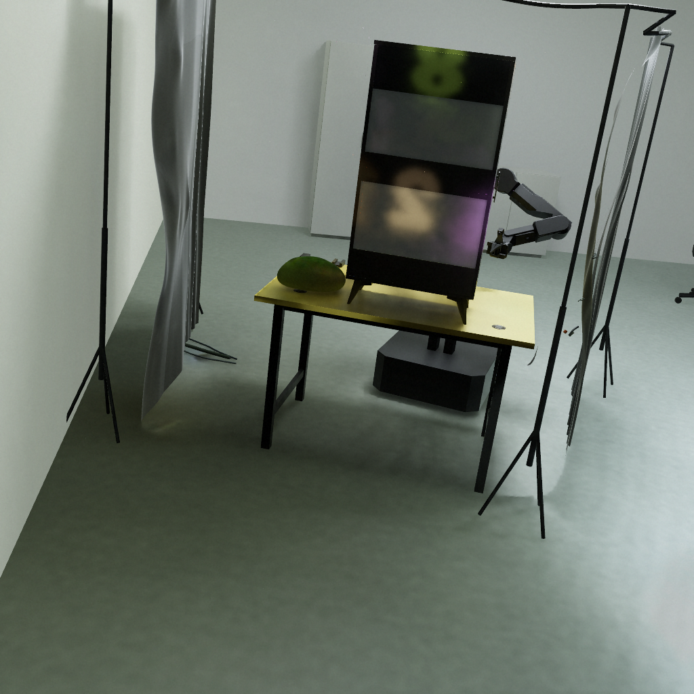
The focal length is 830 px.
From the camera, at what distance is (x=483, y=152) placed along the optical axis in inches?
128.89

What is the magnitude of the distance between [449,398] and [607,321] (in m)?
1.228

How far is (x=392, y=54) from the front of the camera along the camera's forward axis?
127.11 inches

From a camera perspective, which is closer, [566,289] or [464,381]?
[566,289]

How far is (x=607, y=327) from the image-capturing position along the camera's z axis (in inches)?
196.88

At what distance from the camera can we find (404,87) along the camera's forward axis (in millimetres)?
3256

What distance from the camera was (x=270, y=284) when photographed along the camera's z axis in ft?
12.253

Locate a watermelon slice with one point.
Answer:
(303, 272)

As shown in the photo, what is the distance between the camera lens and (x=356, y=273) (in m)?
3.525

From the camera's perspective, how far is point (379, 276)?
11.510 ft

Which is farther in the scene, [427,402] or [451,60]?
[427,402]

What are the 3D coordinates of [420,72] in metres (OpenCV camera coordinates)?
(0.285, -1.065, 3.226)

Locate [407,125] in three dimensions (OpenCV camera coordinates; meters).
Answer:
(0.241, -0.880, 3.302)

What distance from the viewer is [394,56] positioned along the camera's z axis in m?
3.229

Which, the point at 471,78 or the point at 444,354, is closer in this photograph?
the point at 471,78

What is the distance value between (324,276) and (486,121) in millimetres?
949

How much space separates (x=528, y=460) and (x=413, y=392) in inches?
46.40

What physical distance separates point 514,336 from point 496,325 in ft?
0.426
